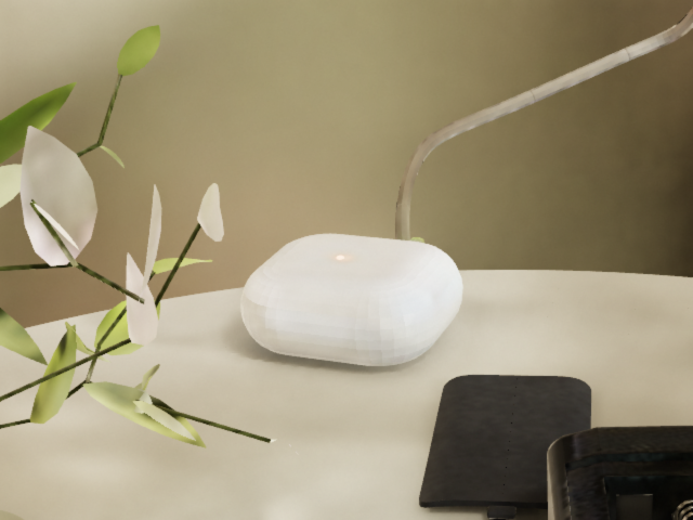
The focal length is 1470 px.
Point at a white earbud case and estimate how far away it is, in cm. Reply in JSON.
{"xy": [303, 308], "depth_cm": 36.3}
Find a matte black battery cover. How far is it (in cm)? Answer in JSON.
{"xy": [478, 425], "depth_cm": 33.1}
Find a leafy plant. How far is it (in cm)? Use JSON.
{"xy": [65, 211], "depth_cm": 12.7}
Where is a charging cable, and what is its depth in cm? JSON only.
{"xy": [521, 98], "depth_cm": 48.3}
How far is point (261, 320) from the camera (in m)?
0.368
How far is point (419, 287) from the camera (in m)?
0.362
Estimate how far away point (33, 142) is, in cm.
12.1
